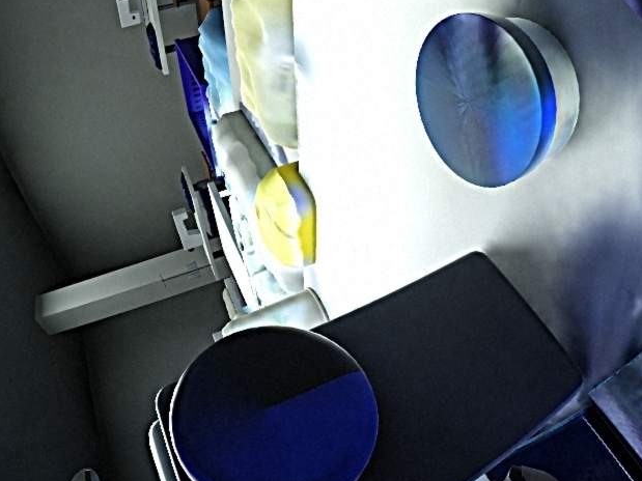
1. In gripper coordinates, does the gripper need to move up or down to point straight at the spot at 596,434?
down
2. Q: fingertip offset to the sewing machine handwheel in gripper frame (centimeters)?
0.3 centimetres right, then 0.2 centimetres up, then 1.3 centimetres forward
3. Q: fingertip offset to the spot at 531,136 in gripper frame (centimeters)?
8.7 centimetres right, then 9.4 centimetres up, then 5.8 centimetres forward
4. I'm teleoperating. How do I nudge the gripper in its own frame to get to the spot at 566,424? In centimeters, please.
15.0 centimetres right, then 6.3 centimetres down, then 6.2 centimetres forward
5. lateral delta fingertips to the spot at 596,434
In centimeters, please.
15.7 centimetres right
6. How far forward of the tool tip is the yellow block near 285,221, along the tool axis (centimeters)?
38.8 centimetres
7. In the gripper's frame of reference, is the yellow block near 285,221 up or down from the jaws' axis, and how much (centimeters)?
4.0 centimetres down
